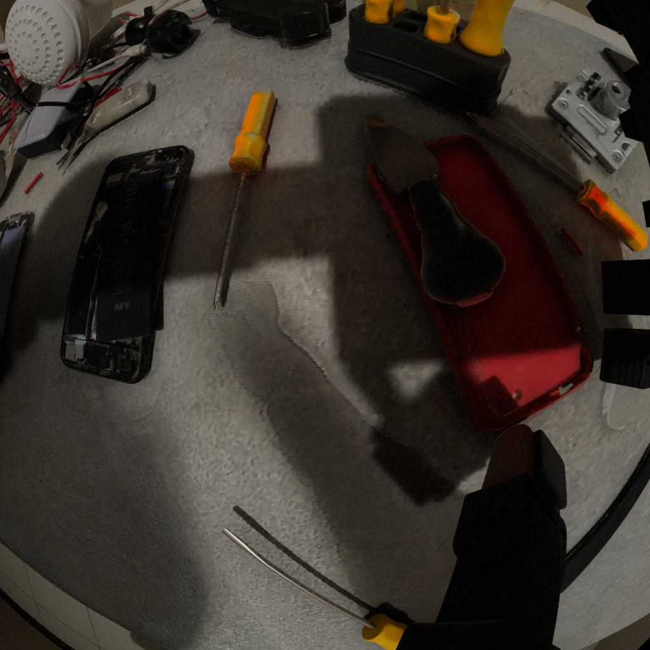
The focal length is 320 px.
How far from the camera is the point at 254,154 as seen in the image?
140mm

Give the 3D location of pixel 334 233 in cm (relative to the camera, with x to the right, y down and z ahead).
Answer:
(0.5, -4.3, 14.5)

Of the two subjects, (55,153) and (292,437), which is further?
(55,153)

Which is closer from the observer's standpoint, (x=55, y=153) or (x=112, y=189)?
(x=112, y=189)

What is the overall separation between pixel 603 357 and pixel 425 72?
173mm

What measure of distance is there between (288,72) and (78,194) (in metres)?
0.168

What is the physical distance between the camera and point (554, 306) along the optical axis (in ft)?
0.425

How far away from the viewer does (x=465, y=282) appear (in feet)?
0.349

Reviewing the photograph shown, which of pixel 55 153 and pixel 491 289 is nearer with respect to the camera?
pixel 491 289

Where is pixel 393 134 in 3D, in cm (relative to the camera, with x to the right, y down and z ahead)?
(3.5, -9.4, 13.8)

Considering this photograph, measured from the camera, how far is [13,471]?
5.49 inches

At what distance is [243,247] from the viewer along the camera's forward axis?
0.483 feet

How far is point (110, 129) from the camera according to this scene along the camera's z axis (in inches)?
6.77

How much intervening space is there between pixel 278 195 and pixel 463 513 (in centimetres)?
15.3

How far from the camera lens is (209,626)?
0.388ft

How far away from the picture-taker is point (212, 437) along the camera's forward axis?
0.135 m

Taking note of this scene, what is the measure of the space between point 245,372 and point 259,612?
133 millimetres

